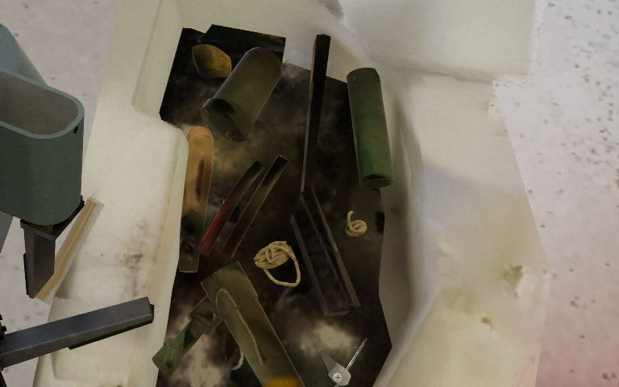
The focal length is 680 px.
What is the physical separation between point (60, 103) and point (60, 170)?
4.3 centimetres

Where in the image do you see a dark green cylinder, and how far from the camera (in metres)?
[381, 172], 0.692 metres

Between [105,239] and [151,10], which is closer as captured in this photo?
[105,239]

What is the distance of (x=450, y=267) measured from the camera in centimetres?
63.7

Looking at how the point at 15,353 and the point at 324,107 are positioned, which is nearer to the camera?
the point at 15,353

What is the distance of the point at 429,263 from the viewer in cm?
64.5

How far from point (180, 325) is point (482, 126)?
0.360m

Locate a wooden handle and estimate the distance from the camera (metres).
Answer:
(196,172), 0.682 metres

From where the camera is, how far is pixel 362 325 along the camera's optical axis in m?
0.681

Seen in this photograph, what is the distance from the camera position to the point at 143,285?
0.615 meters

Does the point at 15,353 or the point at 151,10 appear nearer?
the point at 15,353

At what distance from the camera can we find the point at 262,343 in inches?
24.79

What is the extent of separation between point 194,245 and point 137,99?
15.5 cm

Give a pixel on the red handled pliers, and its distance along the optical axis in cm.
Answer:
(271,177), 69.5 cm

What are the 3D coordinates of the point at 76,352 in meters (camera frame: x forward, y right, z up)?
(0.595, -0.204, -0.139)

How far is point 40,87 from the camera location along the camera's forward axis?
1.448 ft

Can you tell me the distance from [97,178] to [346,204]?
251 mm

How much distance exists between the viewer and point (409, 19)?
0.690 m

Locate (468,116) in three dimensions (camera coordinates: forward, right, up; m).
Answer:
(0.683, 0.160, 0.077)

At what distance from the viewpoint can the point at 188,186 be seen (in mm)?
680
